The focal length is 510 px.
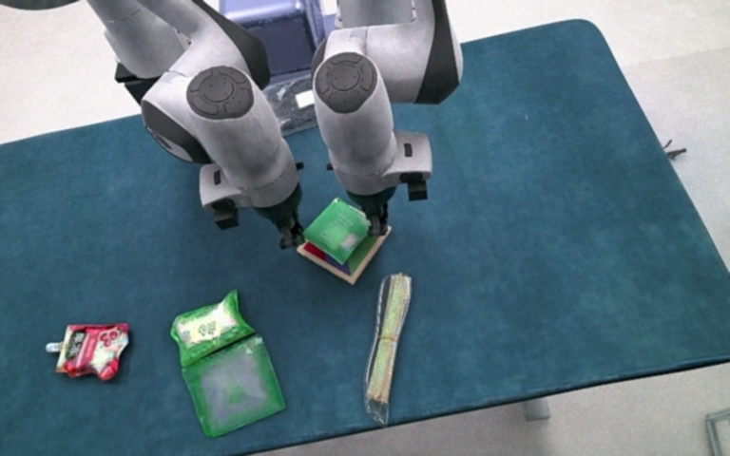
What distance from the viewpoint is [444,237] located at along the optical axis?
861mm

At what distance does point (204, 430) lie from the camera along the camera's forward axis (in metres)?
0.77

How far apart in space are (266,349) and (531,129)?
60.2 cm

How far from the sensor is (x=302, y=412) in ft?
2.50

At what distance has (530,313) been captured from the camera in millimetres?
784

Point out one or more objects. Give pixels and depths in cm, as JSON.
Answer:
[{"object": "red pouch", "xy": [80, 342], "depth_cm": 83.0}, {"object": "tangram puzzle tray", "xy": [350, 280], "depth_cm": 84.0}, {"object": "green square packet", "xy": [336, 242], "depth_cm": 84.1}, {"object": "green snack bag", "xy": [219, 385], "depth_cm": 79.1}]

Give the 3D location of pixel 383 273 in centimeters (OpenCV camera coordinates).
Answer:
(3.0, 7.4, 84.6)

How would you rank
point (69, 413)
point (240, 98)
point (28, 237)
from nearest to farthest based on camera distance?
1. point (240, 98)
2. point (69, 413)
3. point (28, 237)

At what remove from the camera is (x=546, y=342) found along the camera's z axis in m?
0.76

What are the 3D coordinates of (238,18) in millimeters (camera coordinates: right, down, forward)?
(-283, -467, 1146)

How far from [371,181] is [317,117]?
118 millimetres

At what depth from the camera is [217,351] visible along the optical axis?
0.82m

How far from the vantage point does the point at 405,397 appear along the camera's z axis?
752 mm

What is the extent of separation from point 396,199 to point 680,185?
46.7cm

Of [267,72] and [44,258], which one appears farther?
[44,258]

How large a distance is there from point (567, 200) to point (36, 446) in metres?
0.93

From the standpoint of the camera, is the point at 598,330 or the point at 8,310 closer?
the point at 598,330

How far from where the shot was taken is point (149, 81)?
3.707 feet
